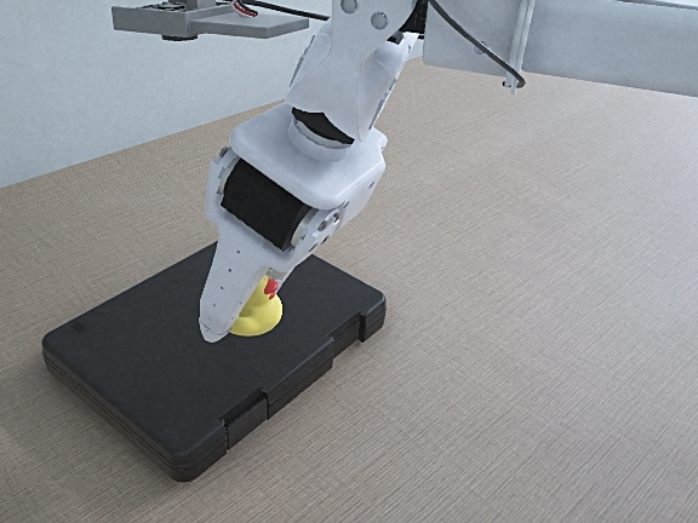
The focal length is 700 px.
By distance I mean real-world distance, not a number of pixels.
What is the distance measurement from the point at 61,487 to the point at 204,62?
36.9cm

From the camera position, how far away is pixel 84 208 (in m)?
0.476

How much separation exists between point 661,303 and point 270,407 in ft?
0.841

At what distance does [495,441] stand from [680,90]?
0.199m

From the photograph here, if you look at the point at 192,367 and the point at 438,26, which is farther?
the point at 192,367

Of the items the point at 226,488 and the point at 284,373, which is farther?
the point at 284,373

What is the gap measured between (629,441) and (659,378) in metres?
0.055

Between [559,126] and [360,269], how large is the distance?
0.296m

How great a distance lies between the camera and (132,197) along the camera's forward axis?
0.491 meters

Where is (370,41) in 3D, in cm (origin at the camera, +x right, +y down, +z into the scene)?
(0.6, -6.5, 20.8)

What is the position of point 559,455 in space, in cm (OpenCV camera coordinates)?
(10.0, 9.3, 33.5)

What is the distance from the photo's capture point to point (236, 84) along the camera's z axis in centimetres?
60.0

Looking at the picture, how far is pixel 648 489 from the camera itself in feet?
1.061

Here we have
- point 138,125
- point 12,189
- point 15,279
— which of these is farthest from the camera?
point 138,125

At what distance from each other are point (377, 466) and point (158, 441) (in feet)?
0.325

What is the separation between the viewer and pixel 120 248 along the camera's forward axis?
1.452 feet

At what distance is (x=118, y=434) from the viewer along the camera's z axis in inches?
12.88

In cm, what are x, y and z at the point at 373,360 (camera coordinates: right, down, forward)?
(1.3, 5.3, 37.9)

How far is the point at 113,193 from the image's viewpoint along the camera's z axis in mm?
494

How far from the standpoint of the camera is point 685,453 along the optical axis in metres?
0.342

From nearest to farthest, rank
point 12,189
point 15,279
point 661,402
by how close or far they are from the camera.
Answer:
point 661,402, point 15,279, point 12,189

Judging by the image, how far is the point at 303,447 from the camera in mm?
329
